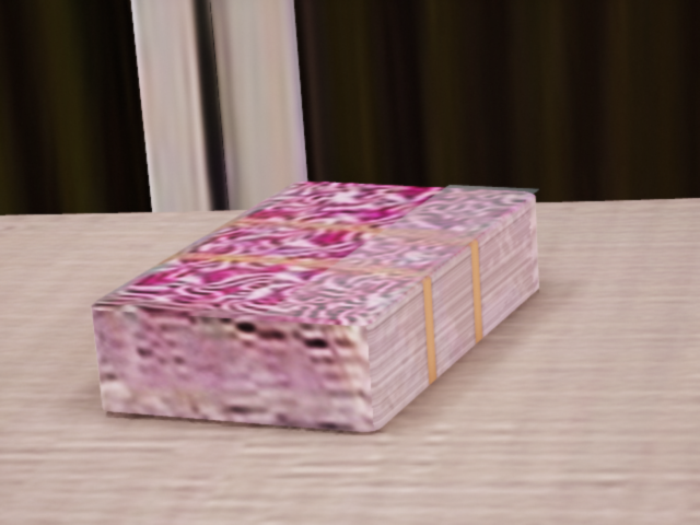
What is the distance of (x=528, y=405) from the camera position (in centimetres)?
39.4

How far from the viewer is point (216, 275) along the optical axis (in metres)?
0.411

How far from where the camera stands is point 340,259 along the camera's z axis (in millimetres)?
415

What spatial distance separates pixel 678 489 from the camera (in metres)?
0.352

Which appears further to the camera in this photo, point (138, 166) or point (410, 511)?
point (138, 166)

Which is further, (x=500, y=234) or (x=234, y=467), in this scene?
(x=500, y=234)

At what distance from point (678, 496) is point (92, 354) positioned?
0.481 ft

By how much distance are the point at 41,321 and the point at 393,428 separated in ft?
0.367

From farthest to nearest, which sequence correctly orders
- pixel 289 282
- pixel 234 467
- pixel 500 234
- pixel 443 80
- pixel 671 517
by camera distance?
1. pixel 443 80
2. pixel 500 234
3. pixel 289 282
4. pixel 234 467
5. pixel 671 517

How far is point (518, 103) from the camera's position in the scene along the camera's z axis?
28.57 inches

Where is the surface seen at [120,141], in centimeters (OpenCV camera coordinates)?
(-8.5, -4.5, 73.8)

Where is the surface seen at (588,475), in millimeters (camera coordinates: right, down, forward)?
(43, 39, 360)

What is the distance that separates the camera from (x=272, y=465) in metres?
0.374

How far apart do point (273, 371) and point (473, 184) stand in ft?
1.173

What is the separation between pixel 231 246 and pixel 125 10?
1.024 ft

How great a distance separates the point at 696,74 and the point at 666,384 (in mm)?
345

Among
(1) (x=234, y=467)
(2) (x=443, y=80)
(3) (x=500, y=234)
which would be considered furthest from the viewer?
(2) (x=443, y=80)

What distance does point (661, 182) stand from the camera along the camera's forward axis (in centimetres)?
73.7

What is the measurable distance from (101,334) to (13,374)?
4.1 centimetres

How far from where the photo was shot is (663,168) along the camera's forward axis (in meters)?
0.735

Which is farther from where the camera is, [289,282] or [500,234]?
[500,234]

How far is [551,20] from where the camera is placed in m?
0.718

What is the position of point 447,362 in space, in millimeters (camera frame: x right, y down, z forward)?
(20, 21, 414)
